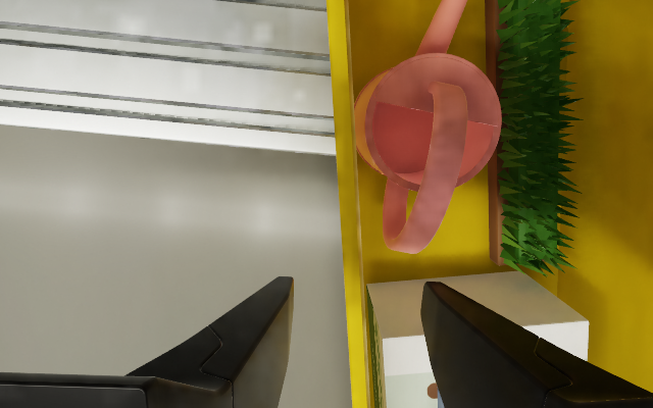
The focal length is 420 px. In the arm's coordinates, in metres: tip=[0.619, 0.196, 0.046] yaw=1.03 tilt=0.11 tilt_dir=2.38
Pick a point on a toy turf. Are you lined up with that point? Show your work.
Toy turf: at (523, 142)
Spot straight below the gripper: (349, 264)
Gap right in the image: about 0.081 m
Gap up in the image: about 0.039 m
Image right, in the arm's axes = (cos(yaw), sin(yaw)) = (cos(1.03), sin(1.03)) = (0.515, 0.857)
Image up, in the arm's axes = (-sin(yaw), cos(yaw)) = (-0.857, 0.515)
Move = gap right * image right + gap up * image up = 0.081 * (0.515, 0.857) + 0.039 * (-0.857, 0.515) = (0.008, 0.090) m
Target = tip + move = (0.619, 0.196) + (0.008, 0.090) = (0.627, 0.286) m
Distance to move = sqrt(0.008^2 + 0.090^2) = 0.090 m
Lined up (within 0.02 m)? 0.090 >= 0.02, so no
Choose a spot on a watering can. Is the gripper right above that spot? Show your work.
Watering can: at (410, 115)
Spot straight below the gripper: (349, 264)
Gap right in the image: about 0.033 m
Gap up in the image: about 0.049 m
Image right, in the arm's axes = (cos(yaw), sin(yaw)) = (cos(1.03), sin(1.03)) = (0.515, 0.857)
Image up, in the arm's axes = (-sin(yaw), cos(yaw)) = (-0.857, 0.515)
Move = gap right * image right + gap up * image up = 0.033 * (0.515, 0.857) + 0.049 * (-0.857, 0.515) = (-0.025, 0.054) m
Target = tip + move = (0.619, 0.196) + (-0.025, 0.054) = (0.594, 0.250) m
Distance to move = sqrt((-0.025)^2 + 0.054^2) = 0.060 m
Lined up (within 0.02 m)? 0.060 >= 0.02, so no
